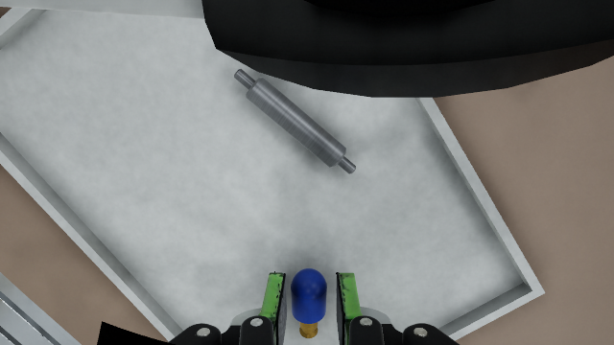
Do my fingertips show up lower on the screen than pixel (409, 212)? yes
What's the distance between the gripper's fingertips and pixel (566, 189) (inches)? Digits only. 5.5
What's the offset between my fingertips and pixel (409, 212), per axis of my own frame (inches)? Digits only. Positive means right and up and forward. (2.0, 1.5, 0.5)
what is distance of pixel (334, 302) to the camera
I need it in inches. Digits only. 7.8
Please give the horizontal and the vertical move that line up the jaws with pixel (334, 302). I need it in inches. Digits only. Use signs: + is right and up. (0.5, -0.5)
